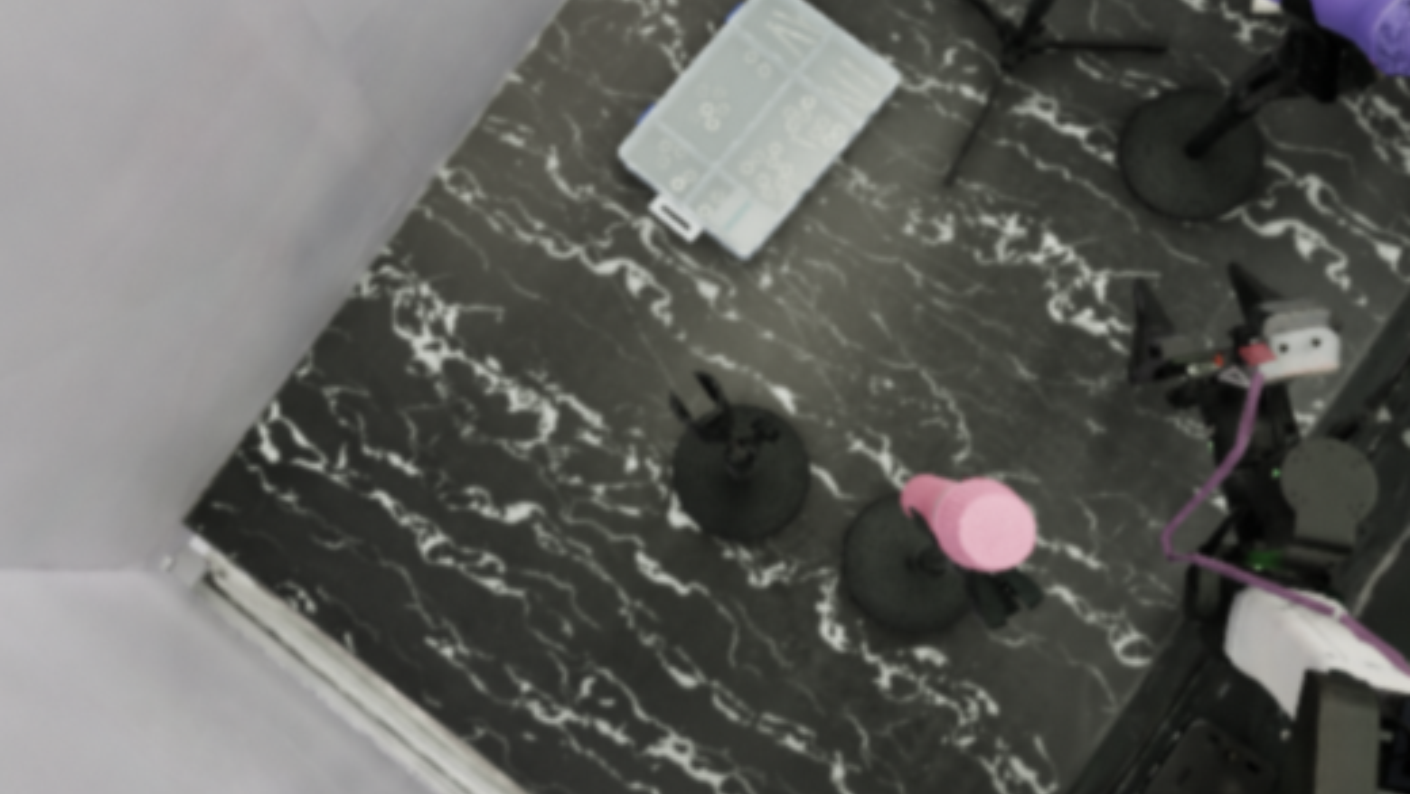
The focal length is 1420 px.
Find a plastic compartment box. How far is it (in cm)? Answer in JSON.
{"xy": [747, 155], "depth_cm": 118.5}
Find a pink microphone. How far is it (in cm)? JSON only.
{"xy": [1001, 521], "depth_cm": 68.5}
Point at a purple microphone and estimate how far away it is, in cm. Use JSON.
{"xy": [1384, 31], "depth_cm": 78.1}
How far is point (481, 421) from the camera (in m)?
1.21
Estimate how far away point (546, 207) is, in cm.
123.1
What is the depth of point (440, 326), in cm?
122.6
